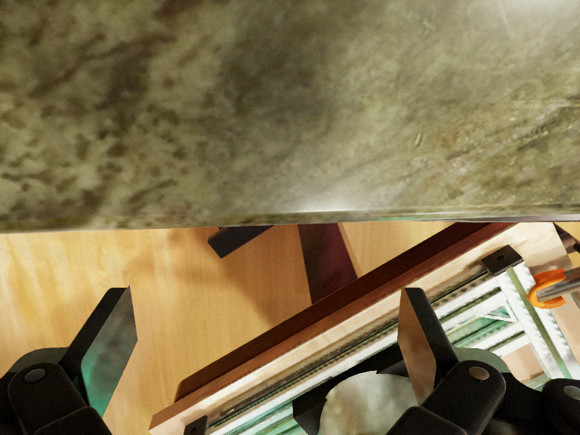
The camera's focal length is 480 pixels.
The distance between the lens and point column 572, row 1 is 34.9 cm.
Measured from the camera, point column 157, row 269 sits behind point column 300, row 359 by 80.4 cm.
The depth offset of point column 168, row 279 relative to point column 338, row 174 is 107.0 cm.
The photo places point column 335, row 146 at a depth of 38.4 cm.
The distance between the lens and point column 286, row 226 is 141.3 cm.
